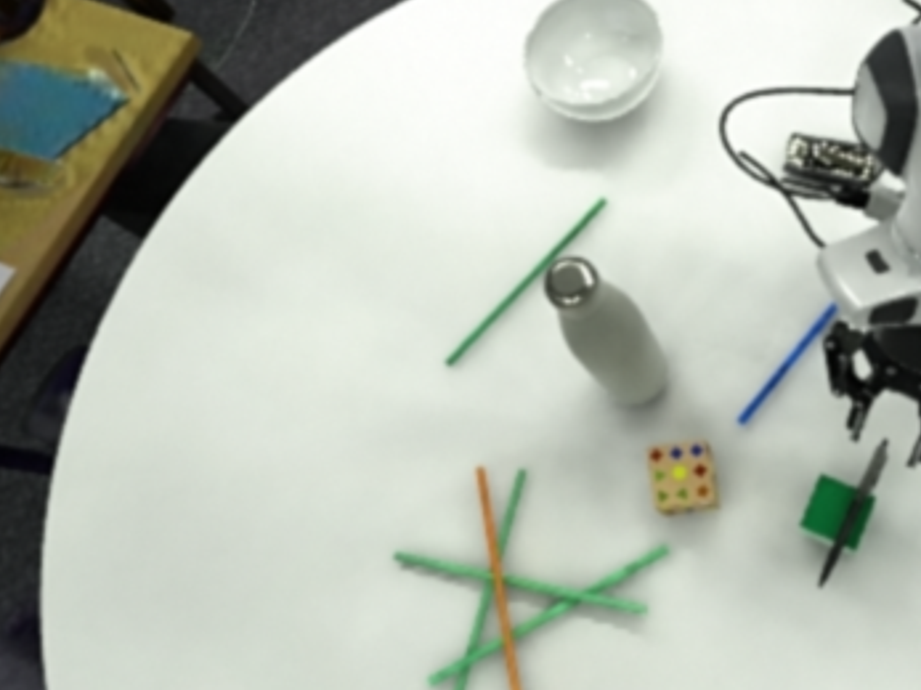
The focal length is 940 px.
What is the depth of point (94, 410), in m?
1.073
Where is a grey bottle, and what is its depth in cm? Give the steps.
Position in the image: (611, 362)
Edges: (586, 369), (647, 323)
Span in the image = √((647 − 586)² + (369 − 323)²) = 76 px
Physical span ≈ 6.5 cm
Distance = focal length × physical span ÷ span in the image = 940 × 6.5 ÷ 76 = 80.4 cm
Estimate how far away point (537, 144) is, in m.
1.059
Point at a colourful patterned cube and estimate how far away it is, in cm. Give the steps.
Position in the image: (670, 479)
Edges: (678, 443), (688, 511)
Span in the image = √((688 − 678)² + (511 − 443)²) = 69 px
Physical span ≈ 5.9 cm
Distance = focal length × physical span ÷ span in the image = 940 × 5.9 ÷ 69 = 80.4 cm
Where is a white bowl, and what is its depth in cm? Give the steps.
Position in the image: (590, 65)
Edges: (523, 51), (662, 51)
Span in the image = 662 − 523 = 139 px
Physical span ≈ 15.5 cm
Distance = focal length × physical span ÷ span in the image = 940 × 15.5 ÷ 139 = 104.8 cm
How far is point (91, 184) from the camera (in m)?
1.206
